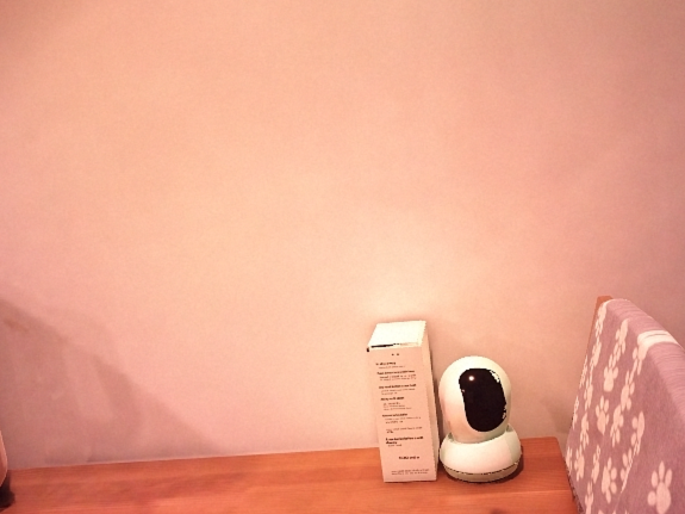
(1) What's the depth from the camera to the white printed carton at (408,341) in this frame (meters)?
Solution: 0.726 m
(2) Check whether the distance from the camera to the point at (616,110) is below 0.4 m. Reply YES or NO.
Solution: NO
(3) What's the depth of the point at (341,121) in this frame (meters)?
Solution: 0.778 m
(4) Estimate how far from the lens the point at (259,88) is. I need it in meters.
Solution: 0.784 m
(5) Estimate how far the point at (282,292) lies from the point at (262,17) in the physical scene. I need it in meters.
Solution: 0.292 m
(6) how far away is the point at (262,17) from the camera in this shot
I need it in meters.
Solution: 0.769 m
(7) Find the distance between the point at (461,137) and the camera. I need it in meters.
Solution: 0.764 m
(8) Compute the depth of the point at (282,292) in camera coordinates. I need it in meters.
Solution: 0.825 m
